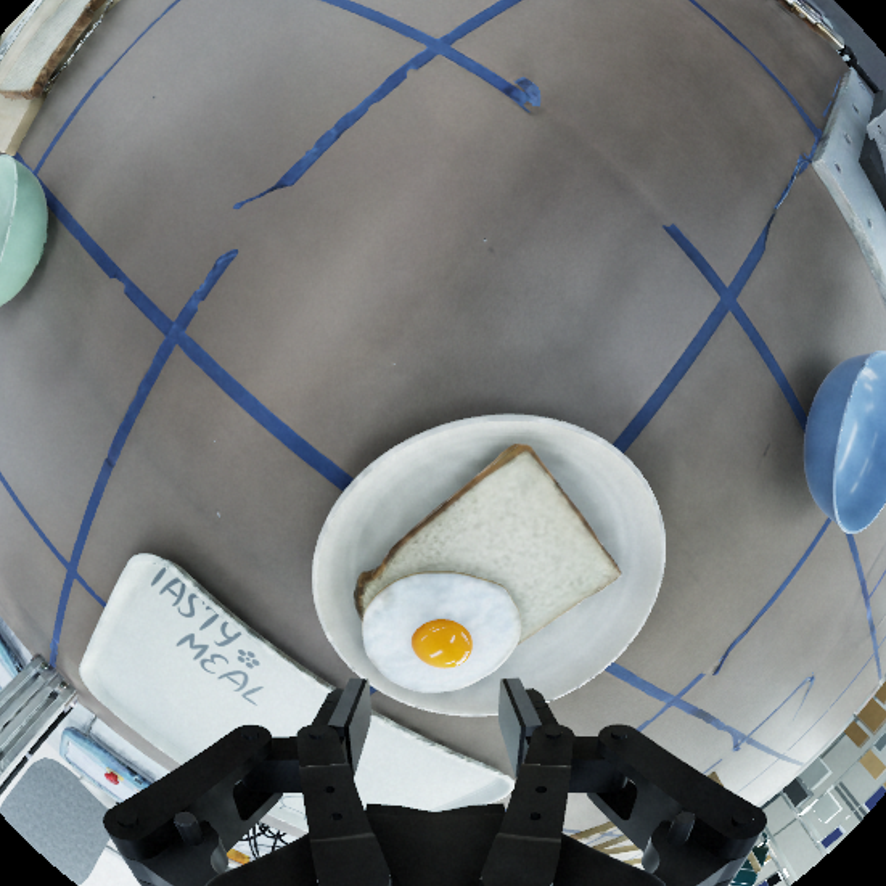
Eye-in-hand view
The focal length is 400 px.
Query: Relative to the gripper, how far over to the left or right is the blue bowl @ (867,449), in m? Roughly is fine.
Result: right: 0.37 m
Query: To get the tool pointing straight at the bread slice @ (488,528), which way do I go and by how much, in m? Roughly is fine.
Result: right: 0.03 m / up: 0.06 m
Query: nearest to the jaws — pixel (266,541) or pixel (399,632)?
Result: pixel (399,632)
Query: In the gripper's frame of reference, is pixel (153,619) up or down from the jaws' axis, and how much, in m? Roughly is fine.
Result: down: 0.03 m
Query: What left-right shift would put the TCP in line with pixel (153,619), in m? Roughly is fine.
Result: left: 0.22 m
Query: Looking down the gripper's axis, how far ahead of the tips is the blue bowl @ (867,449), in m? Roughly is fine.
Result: roughly 0.06 m
